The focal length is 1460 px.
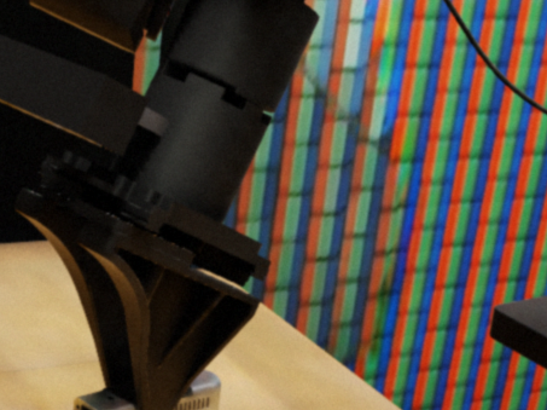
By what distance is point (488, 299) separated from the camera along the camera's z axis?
1.516m

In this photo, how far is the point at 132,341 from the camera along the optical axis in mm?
660

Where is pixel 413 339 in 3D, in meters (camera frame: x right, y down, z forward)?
(0.141, 0.135, 1.483)

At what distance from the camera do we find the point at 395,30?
4.389ft

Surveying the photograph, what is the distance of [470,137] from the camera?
142.7cm

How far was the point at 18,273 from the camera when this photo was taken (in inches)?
39.60

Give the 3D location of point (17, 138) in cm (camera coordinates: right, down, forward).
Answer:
(-19.1, -5.0, 108.8)

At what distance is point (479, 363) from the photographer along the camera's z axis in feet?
5.061

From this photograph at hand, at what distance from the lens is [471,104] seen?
1.413 meters

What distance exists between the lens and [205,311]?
665mm

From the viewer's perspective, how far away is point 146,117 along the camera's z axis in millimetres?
633

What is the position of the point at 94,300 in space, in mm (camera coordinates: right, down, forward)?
(-83, 44, 675)
